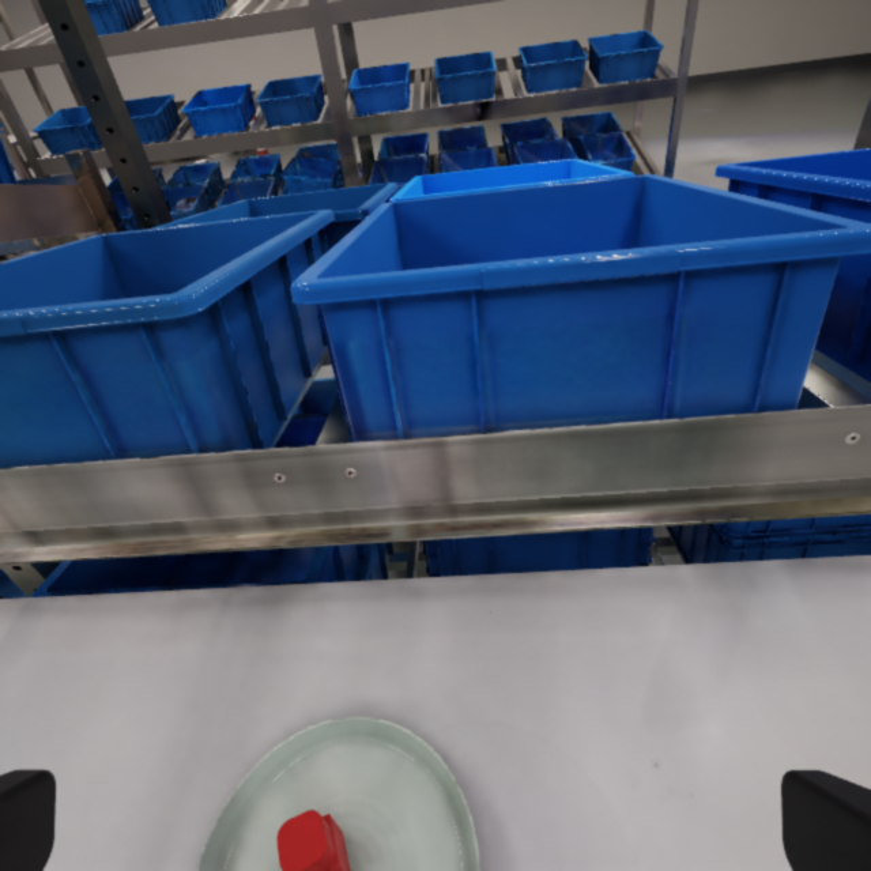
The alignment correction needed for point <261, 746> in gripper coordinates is 13 cm left and 18 cm down.
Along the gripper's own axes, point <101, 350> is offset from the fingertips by 24 cm left, 12 cm up and 32 cm forward.
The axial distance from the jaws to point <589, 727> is 34 cm.
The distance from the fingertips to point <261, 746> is 42 cm.
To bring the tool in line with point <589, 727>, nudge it right.
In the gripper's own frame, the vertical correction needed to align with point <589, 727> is 16 cm down.
